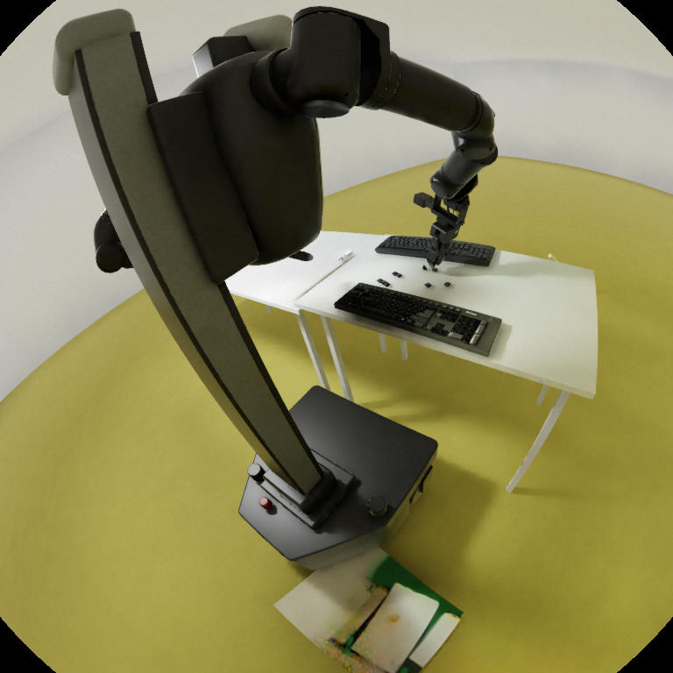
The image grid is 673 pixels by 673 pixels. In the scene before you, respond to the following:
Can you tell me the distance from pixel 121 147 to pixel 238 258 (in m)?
0.236

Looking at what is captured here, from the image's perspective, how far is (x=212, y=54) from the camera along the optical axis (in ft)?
0.991

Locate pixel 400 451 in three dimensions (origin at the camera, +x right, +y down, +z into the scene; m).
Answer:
(0.214, 0.383, 0.939)

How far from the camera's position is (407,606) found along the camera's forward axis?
71.8 centimetres

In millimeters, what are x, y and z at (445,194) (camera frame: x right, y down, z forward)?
(271, -352, 661)

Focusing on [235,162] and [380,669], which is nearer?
[235,162]

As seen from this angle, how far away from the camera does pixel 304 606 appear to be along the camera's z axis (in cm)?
77.6

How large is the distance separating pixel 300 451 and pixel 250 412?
0.222 m

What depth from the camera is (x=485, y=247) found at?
100.1 cm

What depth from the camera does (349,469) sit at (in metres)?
0.930

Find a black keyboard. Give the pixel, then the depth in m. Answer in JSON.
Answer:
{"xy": [464, 334], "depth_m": 0.681}

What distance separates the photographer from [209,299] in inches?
16.48

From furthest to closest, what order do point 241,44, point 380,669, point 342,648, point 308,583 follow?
point 308,583, point 342,648, point 380,669, point 241,44

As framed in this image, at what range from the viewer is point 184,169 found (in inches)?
12.31

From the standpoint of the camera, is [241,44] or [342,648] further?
[342,648]

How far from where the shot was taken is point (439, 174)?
25.13 inches

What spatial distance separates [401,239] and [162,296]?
3.244 ft

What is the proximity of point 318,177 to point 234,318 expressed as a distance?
0.264 meters
